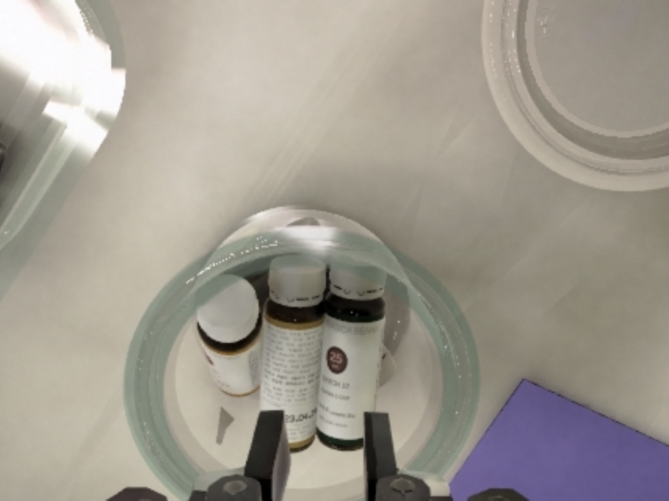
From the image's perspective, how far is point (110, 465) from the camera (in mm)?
332

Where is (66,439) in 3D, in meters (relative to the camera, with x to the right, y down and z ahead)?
(-0.126, 0.089, 0.326)

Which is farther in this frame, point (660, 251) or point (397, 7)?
point (660, 251)

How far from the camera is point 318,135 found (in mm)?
283

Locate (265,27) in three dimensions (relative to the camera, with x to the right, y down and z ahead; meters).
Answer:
(-0.027, -0.086, 0.267)

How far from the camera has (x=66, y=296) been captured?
0.987 ft

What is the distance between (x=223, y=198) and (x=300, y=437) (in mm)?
103

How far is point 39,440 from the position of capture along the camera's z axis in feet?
1.066

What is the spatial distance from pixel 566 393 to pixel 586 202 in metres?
0.096

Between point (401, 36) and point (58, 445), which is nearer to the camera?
point (401, 36)

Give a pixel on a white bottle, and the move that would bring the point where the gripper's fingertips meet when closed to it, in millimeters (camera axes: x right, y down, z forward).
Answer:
(298,331), offset (-11, -24, 66)

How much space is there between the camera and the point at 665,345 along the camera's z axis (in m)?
0.325

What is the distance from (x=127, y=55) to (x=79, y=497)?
212 mm

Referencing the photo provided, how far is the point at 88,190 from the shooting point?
28.5 cm

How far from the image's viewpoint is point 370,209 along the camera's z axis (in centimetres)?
29.5

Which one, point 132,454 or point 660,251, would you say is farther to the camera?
point 132,454

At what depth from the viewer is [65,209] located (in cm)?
28.8

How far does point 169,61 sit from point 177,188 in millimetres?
51
